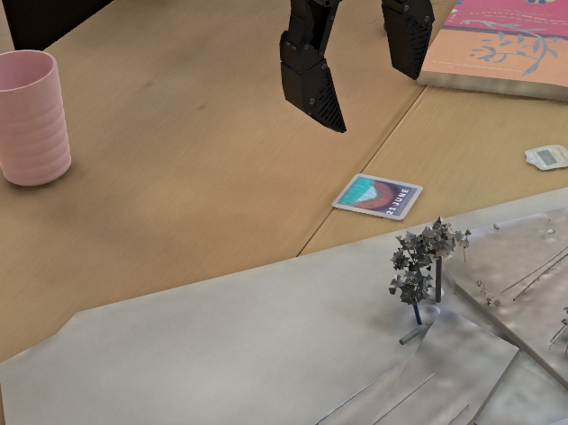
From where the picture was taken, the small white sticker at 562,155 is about 90.5 cm away.
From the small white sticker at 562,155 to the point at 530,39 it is 19.7 cm.
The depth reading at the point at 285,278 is 79.5 cm.
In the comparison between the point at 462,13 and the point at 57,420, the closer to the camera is the point at 57,420.
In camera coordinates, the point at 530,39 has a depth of 105.5 cm.
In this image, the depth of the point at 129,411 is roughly 69.4 cm.
